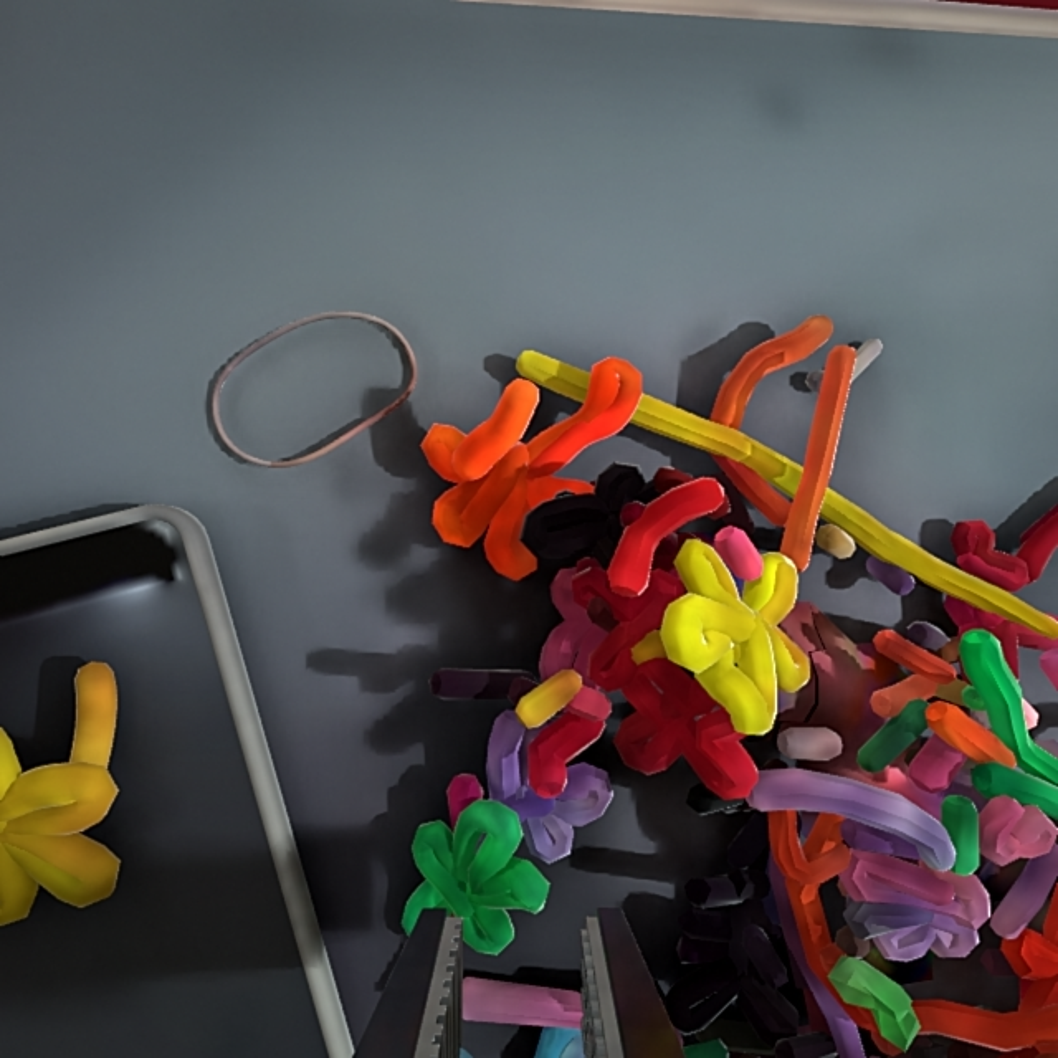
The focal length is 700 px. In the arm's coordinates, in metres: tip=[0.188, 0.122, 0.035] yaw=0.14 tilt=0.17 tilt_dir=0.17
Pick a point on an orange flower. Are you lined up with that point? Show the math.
Orange flower: at (514, 480)
Where the gripper would land: (493, 878)
Error right in the picture ≈ 0.003 m
Error up in the picture ≈ 0.094 m
Picture right, in the arm's axes = (cos(yaw), sin(yaw)) = (cos(0.14), sin(0.14)) = (0.990, 0.140)
Picture up, in the arm's axes = (-sin(yaw), cos(yaw)) = (-0.140, 0.990)
Move = error right × picture right + error up × picture up = 0.003 × (0.990, 0.140) + 0.094 × (-0.140, 0.990) = (-0.010, 0.093) m
Target = tip + move = (0.188, 0.122) + (-0.010, 0.093) = (0.178, 0.215) m
Length of the move = √((-0.010)² + 0.093²) = 0.094 m
Lined up (within 0.02 m)? 0.094 ≥ 0.02, so no
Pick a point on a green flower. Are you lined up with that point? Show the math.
Green flower: at (448, 868)
Where the gripper would land: (493, 878)
Error right in the picture ≈ -0.011 m
Error up in the picture ≈ 0.008 m
Picture right, in the arm's axes = (cos(yaw), sin(yaw)) = (cos(0.14), sin(0.14)) = (0.990, 0.140)
Picture up, in the arm's axes = (-sin(yaw), cos(yaw)) = (-0.140, 0.990)
Move = error right × picture right + error up × picture up = -0.011 × (0.990, 0.140) + 0.008 × (-0.140, 0.990) = (-0.012, 0.006) m
Target = tip + move = (0.188, 0.122) + (-0.012, 0.006) = (0.176, 0.128) m
Length of the move = √((-0.012)² + 0.006²) = 0.013 m
Lined up (within 0.02 m)? 0.013 < 0.02, so yes
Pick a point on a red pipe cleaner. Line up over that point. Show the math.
Red pipe cleaner: at (1038, 554)
Where the gripper would land: (493, 878)
Error right in the picture ≈ 0.143 m
Error up in the picture ≈ 0.078 m
Picture right, in the arm's axes = (cos(yaw), sin(yaw)) = (cos(0.14), sin(0.14)) = (0.990, 0.140)
Picture up, in the arm's axes = (-sin(yaw), cos(yaw)) = (-0.140, 0.990)
Move = error right × picture right + error up × picture up = 0.143 × (0.990, 0.140) + 0.078 × (-0.140, 0.990) = (0.131, 0.097) m
Target = tip + move = (0.188, 0.122) + (0.131, 0.097) = (0.319, 0.219) m
Length of the move = √(0.131² + 0.097²) = 0.163 m
Lined up to begin with (within 0.02 m)? 0.163 ≥ 0.02, so no
